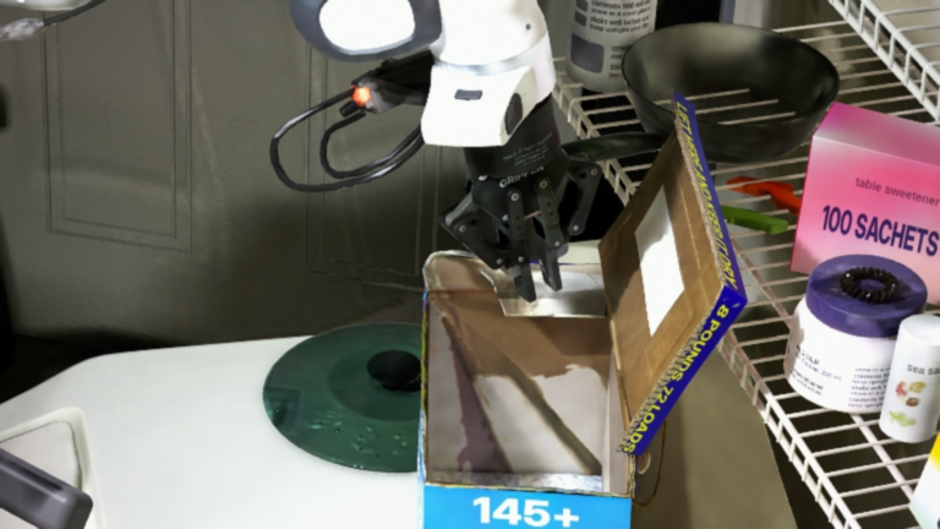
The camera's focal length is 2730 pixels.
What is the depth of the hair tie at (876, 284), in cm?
200.2
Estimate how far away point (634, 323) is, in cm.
215.3
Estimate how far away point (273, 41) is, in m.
3.92
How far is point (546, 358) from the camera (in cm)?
234.0
